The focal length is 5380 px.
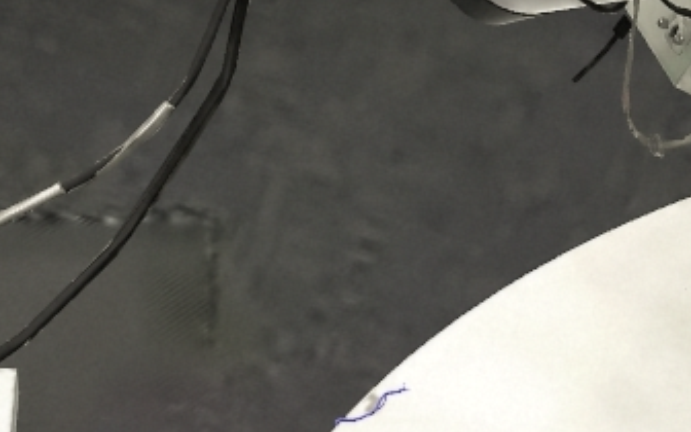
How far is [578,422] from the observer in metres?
3.071

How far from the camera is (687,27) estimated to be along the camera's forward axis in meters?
2.904

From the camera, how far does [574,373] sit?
3.109 meters

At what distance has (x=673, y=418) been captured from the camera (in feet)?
10.080

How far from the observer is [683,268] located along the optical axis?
10.465ft

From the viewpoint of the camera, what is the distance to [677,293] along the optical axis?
3170mm

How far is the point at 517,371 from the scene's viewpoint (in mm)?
3111

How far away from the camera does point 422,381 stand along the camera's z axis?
122.24 inches
